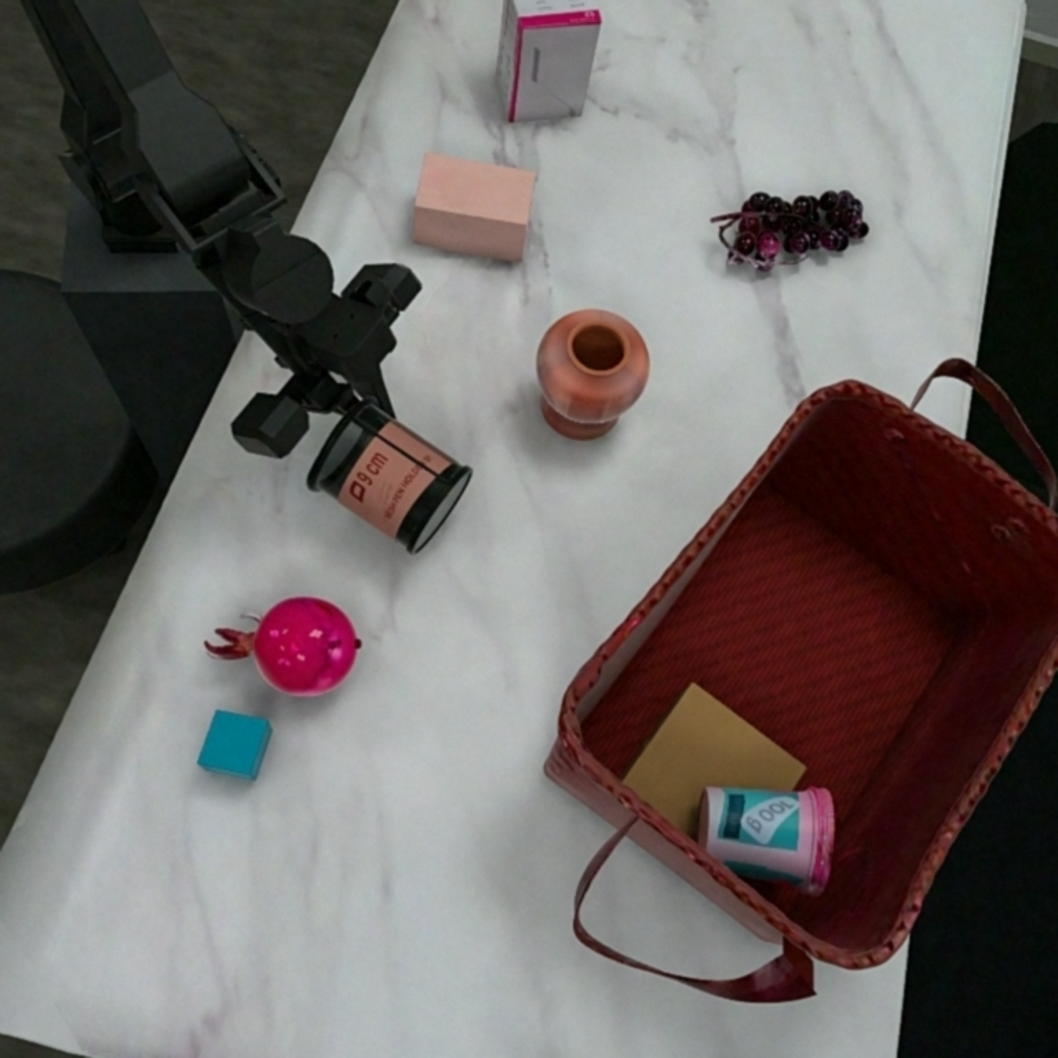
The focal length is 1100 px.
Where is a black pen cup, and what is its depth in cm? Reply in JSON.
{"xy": [387, 473], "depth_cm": 84.2}
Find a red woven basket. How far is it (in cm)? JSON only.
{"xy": [853, 520], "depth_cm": 93.7}
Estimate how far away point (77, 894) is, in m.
0.807
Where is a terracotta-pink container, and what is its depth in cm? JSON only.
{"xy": [576, 350], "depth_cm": 95.0}
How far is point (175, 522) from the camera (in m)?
0.923
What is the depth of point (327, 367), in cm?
81.0
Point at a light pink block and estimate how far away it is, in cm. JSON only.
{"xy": [456, 210], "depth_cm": 98.1}
